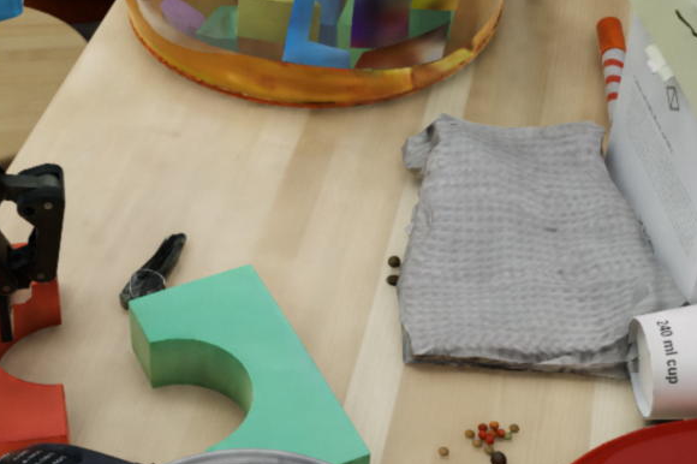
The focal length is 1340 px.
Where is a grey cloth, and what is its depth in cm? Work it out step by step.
Pixel: (501, 231)
Edge pixels: (408, 240), (651, 252)
Size in pixels = √((651 - 408)² + (252 - 240)²) = 243 px
Physical size ≈ 13.9 cm
Depth = focal length · physical size / size in pixels = 1340 · 13.9 / 243 = 76.7 cm
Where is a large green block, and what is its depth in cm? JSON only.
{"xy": [174, 334], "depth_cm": 72.6}
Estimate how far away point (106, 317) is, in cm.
78.9
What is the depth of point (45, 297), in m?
0.769
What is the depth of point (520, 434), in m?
0.715
